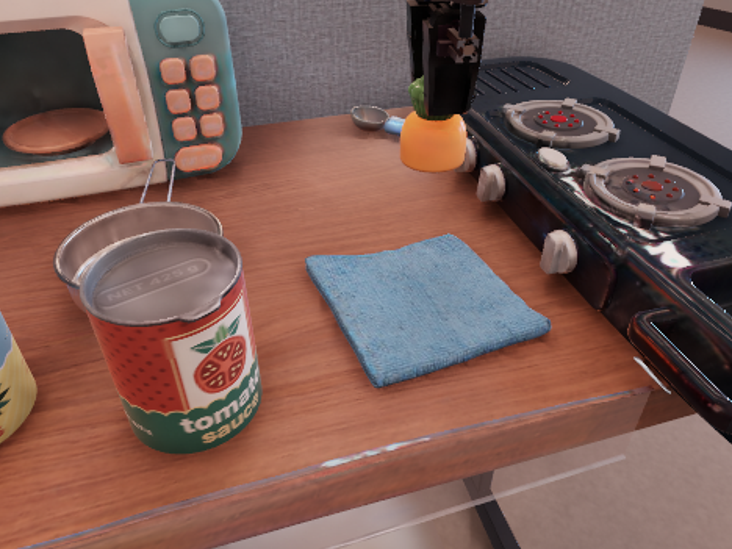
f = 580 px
As the crow flies, the tomato sauce can at (x=222, y=374) to the blue folded cloth at (x=423, y=305) is 13cm.
The estimated distance from the surface at (x=602, y=88) to the surface at (x=172, y=362) is 45cm.
The range from the camera to the surface at (x=602, y=88) is 51cm.
The depth at the tomato sauce can at (x=222, y=374) is 25cm.
Between the surface at (x=676, y=149) and the surface at (x=329, y=301), the one lying at greater depth is the surface at (x=676, y=149).
Behind the surface at (x=484, y=409), at a greater camera distance, sits the blue folded cloth at (x=423, y=305), by 5cm.
The surface at (x=484, y=409) and the surface at (x=676, y=149) sit about 27cm from each other.
